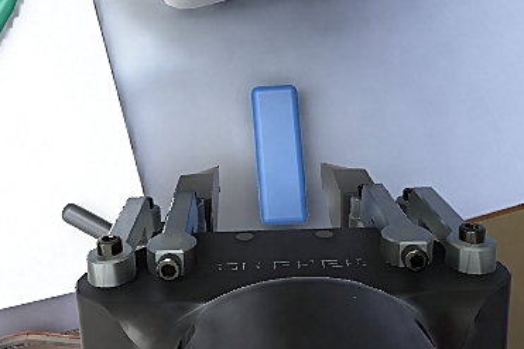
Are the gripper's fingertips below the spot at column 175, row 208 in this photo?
no
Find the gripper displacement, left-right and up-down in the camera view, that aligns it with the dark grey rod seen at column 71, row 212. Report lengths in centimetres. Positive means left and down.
9.2, 2.7
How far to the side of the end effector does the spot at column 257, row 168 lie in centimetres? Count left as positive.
0.4
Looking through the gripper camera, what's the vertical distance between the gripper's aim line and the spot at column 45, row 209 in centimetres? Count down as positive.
2.9
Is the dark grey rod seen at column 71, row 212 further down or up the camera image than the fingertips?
down
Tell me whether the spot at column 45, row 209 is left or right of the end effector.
left
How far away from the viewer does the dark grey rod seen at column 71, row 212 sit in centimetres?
26.3
